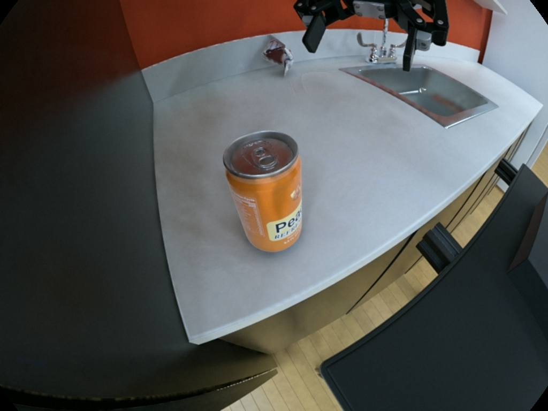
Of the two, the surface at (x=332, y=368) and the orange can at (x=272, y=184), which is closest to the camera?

orange can at (x=272, y=184)

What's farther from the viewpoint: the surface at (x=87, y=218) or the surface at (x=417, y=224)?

surface at (x=417, y=224)

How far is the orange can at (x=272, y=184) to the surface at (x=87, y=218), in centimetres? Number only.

11.8

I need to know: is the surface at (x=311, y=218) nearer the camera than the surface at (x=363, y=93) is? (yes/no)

Yes.

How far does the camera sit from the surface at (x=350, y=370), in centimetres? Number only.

17.5

